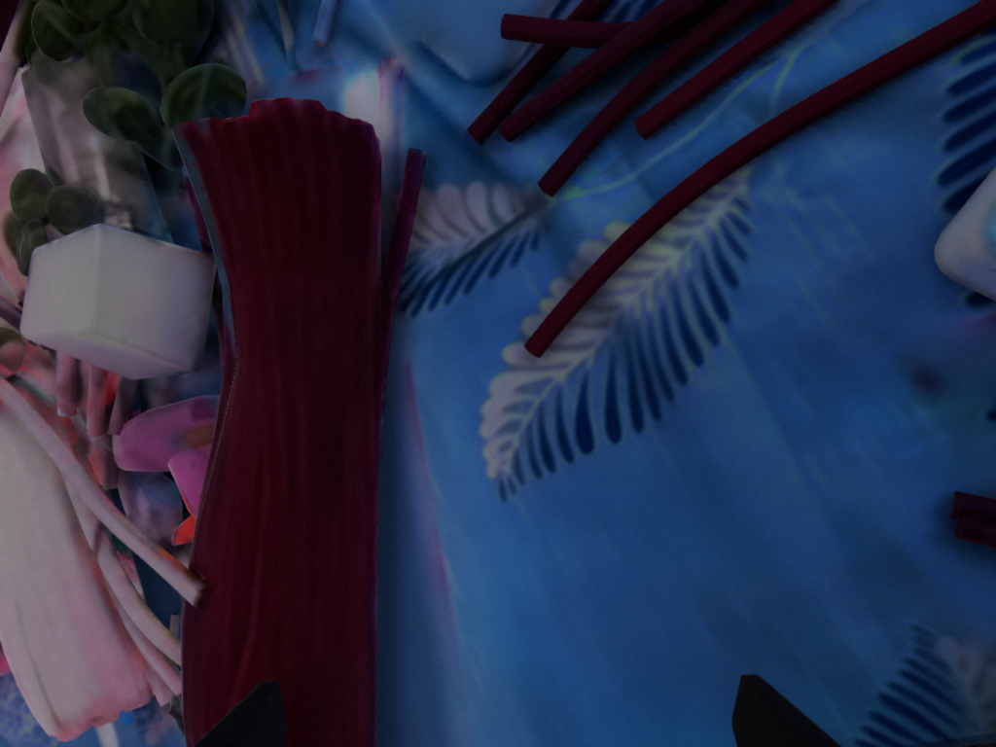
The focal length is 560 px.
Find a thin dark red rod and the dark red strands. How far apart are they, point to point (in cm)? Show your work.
Thin dark red rod: at (578, 295), depth ≈ 18.9 cm
Dark red strands: at (542, 32), depth ≈ 18.5 cm
Gap across the image ≈ 8.8 cm
Depth gap = 18.9 − 18.5 = 0.4 cm
Distance = √(gap across the image² + depth gap²) = √(8.8² + 0.4²) = 8.8 cm
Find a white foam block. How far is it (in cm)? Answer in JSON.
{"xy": [93, 288], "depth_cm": 19.7}
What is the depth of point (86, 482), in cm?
23.8
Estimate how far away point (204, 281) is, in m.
0.234
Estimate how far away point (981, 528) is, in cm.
14.3
